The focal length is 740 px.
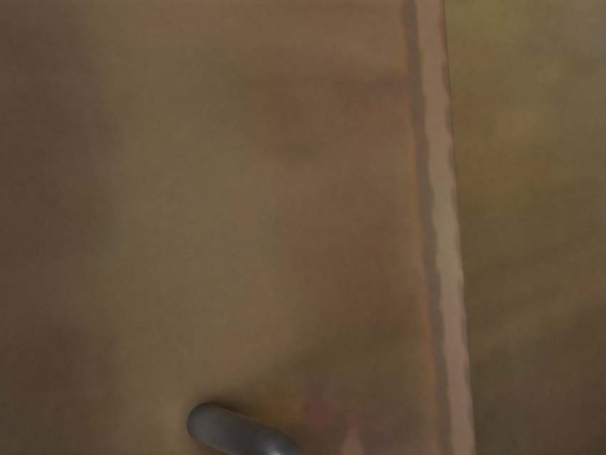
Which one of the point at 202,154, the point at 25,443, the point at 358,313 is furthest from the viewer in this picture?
the point at 358,313

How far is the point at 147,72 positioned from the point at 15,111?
28mm

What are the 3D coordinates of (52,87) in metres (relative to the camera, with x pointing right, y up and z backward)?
(-0.046, 0.025, -0.136)

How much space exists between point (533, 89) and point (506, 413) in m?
0.171

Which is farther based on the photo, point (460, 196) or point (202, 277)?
point (460, 196)

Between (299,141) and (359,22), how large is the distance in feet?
0.121

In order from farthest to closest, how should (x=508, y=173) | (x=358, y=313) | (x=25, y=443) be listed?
(x=508, y=173) > (x=358, y=313) > (x=25, y=443)

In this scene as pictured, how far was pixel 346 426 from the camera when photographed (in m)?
0.188

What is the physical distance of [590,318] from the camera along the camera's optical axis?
44.2 centimetres

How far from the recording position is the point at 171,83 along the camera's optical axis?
0.152 m

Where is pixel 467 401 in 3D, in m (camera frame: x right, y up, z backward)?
(0.049, -0.052, -0.221)

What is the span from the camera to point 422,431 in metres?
0.208

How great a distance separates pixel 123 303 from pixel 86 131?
0.111 feet

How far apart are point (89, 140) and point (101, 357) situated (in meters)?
0.041

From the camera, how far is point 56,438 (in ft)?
0.453

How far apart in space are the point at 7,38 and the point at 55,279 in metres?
0.044

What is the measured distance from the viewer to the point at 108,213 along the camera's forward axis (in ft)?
0.472

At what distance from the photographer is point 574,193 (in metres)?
0.426

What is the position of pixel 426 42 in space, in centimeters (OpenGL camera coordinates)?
(3.4, 5.1, -20.5)

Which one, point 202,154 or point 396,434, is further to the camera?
point 396,434

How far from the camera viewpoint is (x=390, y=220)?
197mm

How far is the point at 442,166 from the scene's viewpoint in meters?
0.211

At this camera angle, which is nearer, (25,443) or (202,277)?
(25,443)
